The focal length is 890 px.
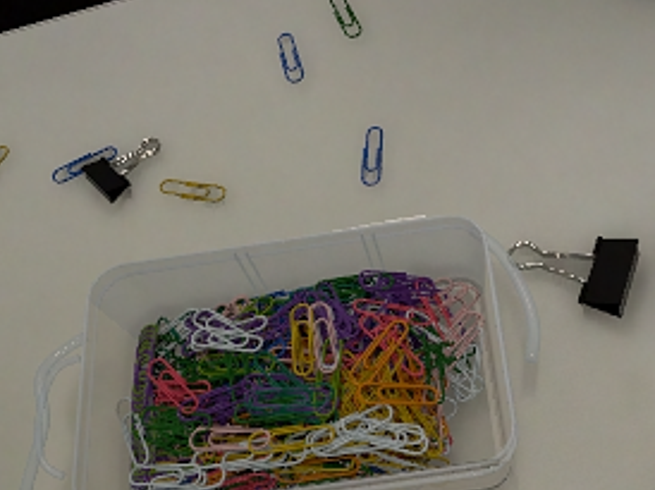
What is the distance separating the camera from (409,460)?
0.305m

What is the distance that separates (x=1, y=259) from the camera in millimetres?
397

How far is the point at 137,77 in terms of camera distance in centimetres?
43.2

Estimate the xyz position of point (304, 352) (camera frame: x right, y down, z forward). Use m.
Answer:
(-0.007, 0.039, 0.322)

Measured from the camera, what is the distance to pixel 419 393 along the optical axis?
30.9cm

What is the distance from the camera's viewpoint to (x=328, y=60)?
414 millimetres

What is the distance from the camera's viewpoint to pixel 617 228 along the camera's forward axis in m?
0.342

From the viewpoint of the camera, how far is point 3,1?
0.882m

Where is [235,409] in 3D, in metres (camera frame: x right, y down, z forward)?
(-0.031, 0.057, 0.312)

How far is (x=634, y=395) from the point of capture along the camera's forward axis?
30.9 cm

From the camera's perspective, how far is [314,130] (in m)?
0.396
